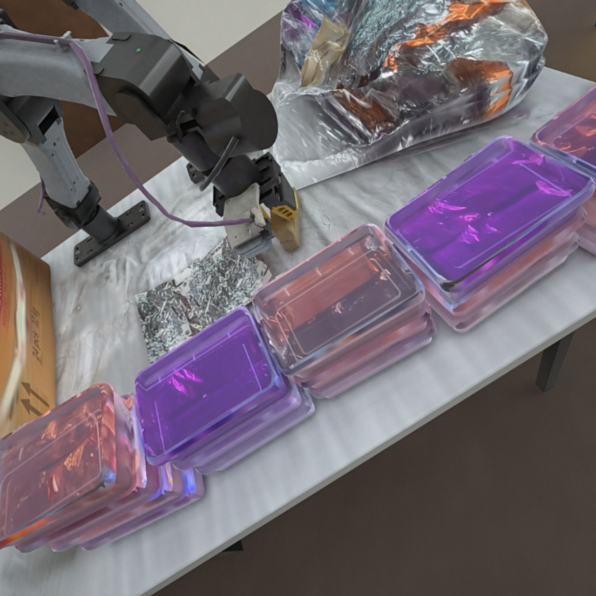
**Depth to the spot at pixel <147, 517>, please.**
461 mm

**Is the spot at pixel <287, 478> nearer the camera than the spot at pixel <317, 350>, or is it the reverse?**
the spot at pixel <317, 350>

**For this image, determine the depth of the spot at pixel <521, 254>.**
387 mm

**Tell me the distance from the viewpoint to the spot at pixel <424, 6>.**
590 mm

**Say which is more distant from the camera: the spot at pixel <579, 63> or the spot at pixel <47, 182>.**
the spot at pixel <579, 63>

